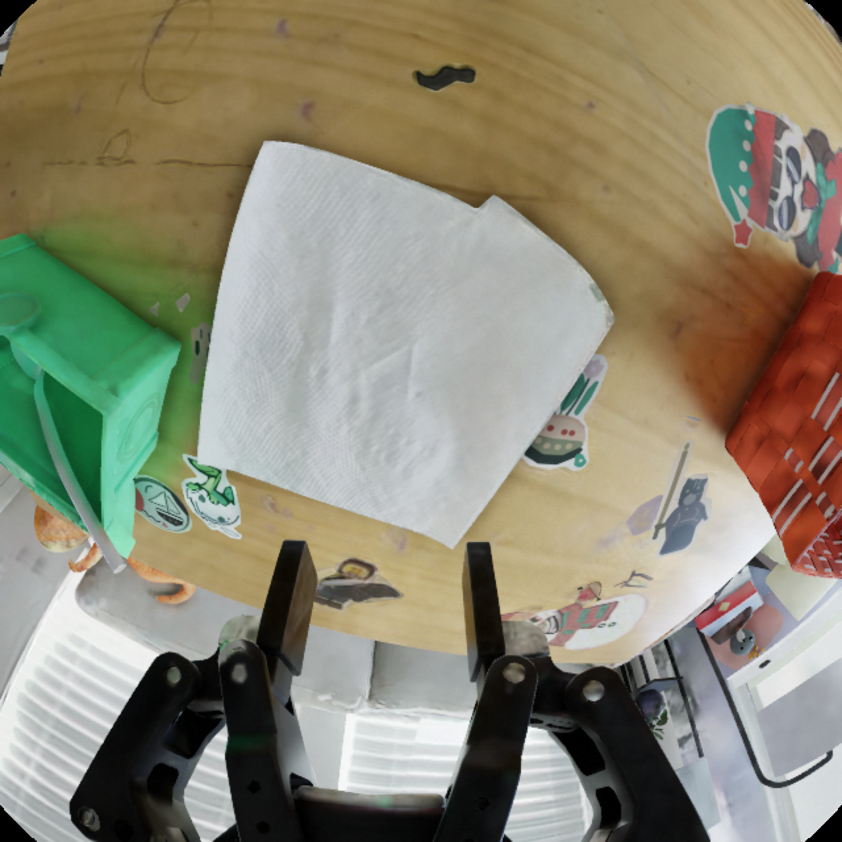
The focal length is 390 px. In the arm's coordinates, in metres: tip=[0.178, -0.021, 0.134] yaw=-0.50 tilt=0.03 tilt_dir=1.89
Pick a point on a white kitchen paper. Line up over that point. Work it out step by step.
White kitchen paper: at (334, 284)
Where the gripper would land: (399, 440)
Gap right in the picture ≈ -0.022 m
Gap up in the picture ≈ 0.069 m
Picture right, in the arm's axes = (cos(yaw), sin(yaw)) = (cos(-0.50), sin(-0.50)) = (0.878, -0.479)
Picture up, in the arm's axes = (-sin(yaw), cos(yaw)) = (0.479, 0.878)
Move = gap right · picture right + gap up · picture up = -0.022 · (0.878, -0.479) + 0.069 · (0.479, 0.878) = (0.014, 0.071) m
Goal = tip + move = (0.178, -0.021) + (0.014, 0.071) = (0.192, 0.050) m
Distance to move = √(0.014² + 0.071²) = 0.072 m
Lined up before moving (within 0.02 m)? 0.072 ≥ 0.02, so no
